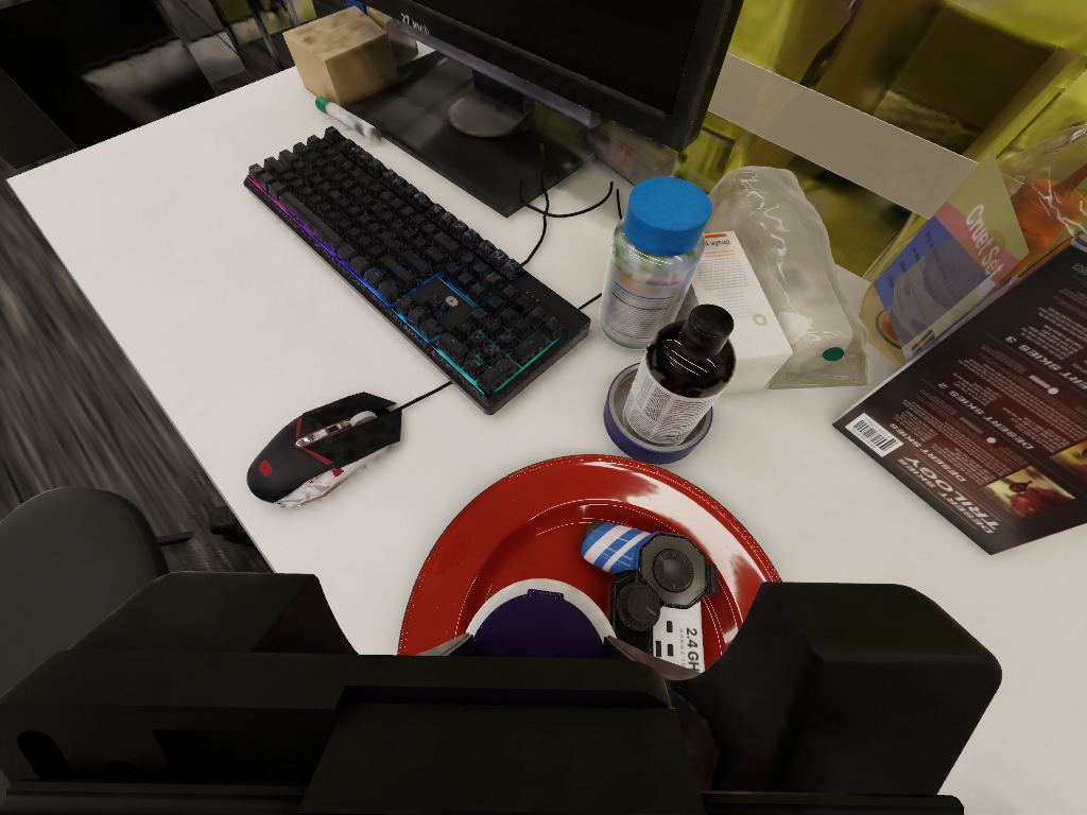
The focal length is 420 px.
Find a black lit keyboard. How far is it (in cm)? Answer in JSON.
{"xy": [354, 194], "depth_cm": 45.8}
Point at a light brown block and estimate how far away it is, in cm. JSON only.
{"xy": [337, 49], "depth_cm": 53.9}
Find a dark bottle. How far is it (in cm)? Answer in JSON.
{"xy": [670, 376], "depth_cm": 26.5}
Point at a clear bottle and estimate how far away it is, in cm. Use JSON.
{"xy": [660, 288], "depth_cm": 32.3}
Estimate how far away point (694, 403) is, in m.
0.276
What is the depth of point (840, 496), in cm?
33.5
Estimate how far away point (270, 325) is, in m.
0.411
